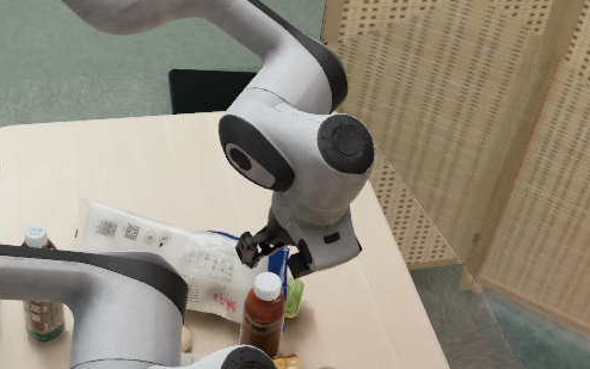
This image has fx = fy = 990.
Input: distance from pixel column 557, row 161 to the brown bottle seen at column 262, row 333?
[A] 0.34 meters
[B] 1.13 meters
[C] 0.62 meters
Output: [B]
Input: Tell me how far into the scene pixel column 552, row 182 sits, measured from the camera.
[A] 2.37 meters
[B] 5.01 meters
Output: [A]
Input: Order the brown bottle seen at column 262, row 333 and pixel column 394, row 159 by distance to the camera: which is closest?
[A] pixel column 394, row 159
[B] the brown bottle seen at column 262, row 333
Output: [B]
Input: Pixel column 223, row 124 closer than pixel column 557, row 161?
[A] Yes
[B] No
Output: [A]
Input: Compare pixel column 323, row 251 with pixel column 413, row 149: which one is closer to the camera?
[A] pixel column 413, row 149
[B] pixel column 323, row 251
Output: [B]
